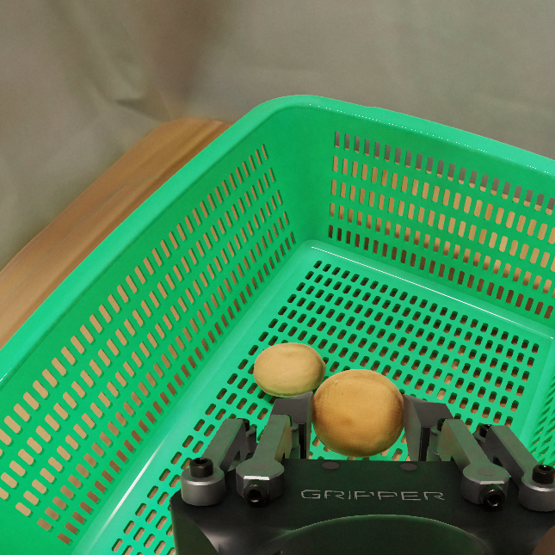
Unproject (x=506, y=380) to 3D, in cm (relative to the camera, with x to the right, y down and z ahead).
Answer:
(13.5, 5.9, 30.6)

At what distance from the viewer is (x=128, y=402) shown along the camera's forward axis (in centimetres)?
27.8

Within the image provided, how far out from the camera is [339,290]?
36.5 centimetres

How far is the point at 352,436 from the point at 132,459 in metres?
0.140

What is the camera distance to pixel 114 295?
0.260 metres

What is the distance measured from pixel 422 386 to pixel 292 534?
232 millimetres

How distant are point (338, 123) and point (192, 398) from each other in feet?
0.614

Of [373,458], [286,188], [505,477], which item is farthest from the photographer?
[286,188]

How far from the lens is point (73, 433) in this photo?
0.249m

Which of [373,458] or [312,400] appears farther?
[373,458]

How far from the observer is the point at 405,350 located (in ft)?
1.073

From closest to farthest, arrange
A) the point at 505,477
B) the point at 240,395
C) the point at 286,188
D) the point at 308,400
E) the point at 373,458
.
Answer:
the point at 505,477 → the point at 308,400 → the point at 373,458 → the point at 240,395 → the point at 286,188

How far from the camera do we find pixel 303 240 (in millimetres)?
392

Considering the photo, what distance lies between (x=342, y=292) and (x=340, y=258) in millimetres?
31

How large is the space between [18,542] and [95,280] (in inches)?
5.08

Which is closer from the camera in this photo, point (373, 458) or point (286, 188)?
point (373, 458)

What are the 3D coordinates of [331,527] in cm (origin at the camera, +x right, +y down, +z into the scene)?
(0.9, 4.2, 8.7)

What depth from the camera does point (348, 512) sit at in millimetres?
111

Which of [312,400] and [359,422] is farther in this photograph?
[312,400]

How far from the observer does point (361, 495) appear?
0.118 meters

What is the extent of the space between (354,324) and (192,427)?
0.385 ft

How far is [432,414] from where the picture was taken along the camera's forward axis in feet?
0.584

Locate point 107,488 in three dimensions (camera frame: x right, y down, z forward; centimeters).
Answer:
(-9.2, 10.8, 27.2)
